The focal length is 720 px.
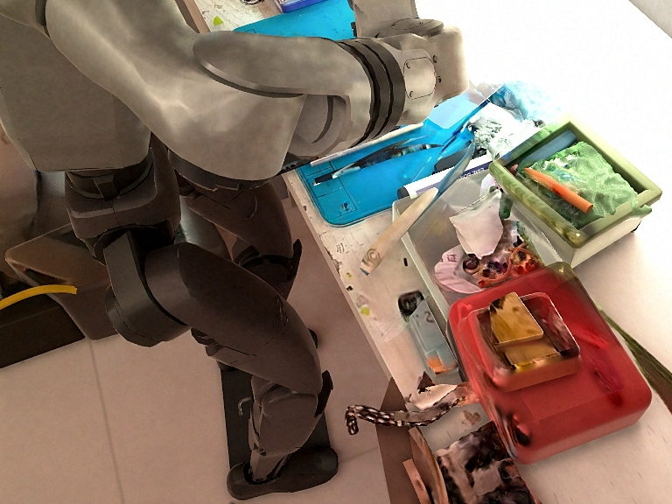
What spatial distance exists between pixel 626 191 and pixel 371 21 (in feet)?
0.773

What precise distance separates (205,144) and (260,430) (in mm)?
783

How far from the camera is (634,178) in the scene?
0.562m

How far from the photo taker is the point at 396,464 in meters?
0.509

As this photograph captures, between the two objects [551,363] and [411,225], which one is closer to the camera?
[551,363]

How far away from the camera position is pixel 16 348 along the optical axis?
1441mm

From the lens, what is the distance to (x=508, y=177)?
1.880 ft

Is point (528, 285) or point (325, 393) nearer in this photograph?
point (528, 285)

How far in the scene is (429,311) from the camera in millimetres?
566

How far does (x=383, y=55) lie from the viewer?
1.388ft

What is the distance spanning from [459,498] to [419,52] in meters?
0.294

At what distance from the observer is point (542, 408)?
0.485 m

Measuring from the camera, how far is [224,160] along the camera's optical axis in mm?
359

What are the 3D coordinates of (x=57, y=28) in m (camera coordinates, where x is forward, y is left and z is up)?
(0.390, 0.151, 0.121)

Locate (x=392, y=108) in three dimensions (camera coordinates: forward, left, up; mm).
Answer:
(425, -33, 84)

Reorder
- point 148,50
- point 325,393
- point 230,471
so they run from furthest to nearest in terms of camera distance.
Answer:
point 230,471
point 325,393
point 148,50

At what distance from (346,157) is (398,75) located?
25.0 cm
